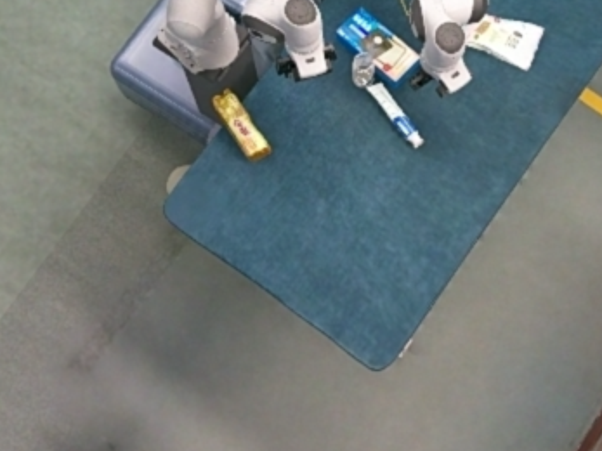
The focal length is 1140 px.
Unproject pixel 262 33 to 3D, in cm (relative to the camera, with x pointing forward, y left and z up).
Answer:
(250.2, 8.4, 42.2)

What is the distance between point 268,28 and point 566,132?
1.578 m

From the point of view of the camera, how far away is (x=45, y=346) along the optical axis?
364.4 cm

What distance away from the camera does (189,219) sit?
295.2 centimetres

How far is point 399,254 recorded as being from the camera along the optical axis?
2.902 m

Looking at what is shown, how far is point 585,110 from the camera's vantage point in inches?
148.06

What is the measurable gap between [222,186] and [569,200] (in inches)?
50.74

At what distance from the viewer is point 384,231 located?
2.919 metres

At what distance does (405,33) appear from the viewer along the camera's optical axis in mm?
3057

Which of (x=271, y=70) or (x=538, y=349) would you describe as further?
(x=538, y=349)

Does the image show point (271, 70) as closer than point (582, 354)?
Yes

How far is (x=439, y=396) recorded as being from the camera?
11.626 feet

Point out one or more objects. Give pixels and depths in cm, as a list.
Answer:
- yellow biscuit packet [229, 106]: 296.9 cm
- white snack bag [491, 37]: 300.1 cm

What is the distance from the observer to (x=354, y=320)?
2864 millimetres

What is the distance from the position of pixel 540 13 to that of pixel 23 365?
6.298 ft

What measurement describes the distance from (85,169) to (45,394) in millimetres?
748

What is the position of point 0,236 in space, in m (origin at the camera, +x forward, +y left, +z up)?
(3.745, 0.984, -0.037)

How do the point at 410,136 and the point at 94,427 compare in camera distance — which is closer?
the point at 410,136
